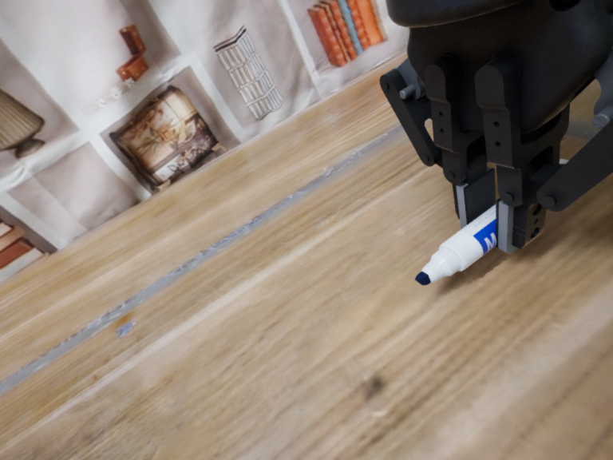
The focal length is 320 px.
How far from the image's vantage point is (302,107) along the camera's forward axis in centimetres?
60.9

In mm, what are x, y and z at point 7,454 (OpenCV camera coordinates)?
(-220, 166, 234)

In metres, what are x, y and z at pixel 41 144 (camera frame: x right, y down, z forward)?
(-0.376, -0.120, 0.450)

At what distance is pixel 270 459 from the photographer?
6.54 inches

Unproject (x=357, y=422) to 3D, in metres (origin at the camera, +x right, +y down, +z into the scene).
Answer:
(0.026, 0.099, 0.164)

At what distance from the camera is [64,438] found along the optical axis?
0.742 feet

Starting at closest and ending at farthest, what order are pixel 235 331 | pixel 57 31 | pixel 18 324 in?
pixel 235 331
pixel 18 324
pixel 57 31

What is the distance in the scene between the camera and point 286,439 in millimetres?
170

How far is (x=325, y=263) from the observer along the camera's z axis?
0.852ft

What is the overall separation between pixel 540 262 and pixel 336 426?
0.503ft

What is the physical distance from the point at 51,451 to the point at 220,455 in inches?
5.54

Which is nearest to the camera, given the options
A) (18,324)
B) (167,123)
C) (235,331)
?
(235,331)

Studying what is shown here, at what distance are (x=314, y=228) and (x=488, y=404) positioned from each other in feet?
0.624

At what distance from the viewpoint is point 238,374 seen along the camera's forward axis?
212 millimetres

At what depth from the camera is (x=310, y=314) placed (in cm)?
22.7

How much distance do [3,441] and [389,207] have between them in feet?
1.184

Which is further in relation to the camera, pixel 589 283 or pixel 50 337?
pixel 50 337

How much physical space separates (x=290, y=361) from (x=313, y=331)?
0.024m

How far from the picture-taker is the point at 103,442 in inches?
8.34

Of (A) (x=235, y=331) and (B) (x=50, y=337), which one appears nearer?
(A) (x=235, y=331)

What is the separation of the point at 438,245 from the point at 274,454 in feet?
0.551

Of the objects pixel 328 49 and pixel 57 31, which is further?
pixel 328 49

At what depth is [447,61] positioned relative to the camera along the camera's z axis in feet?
0.439
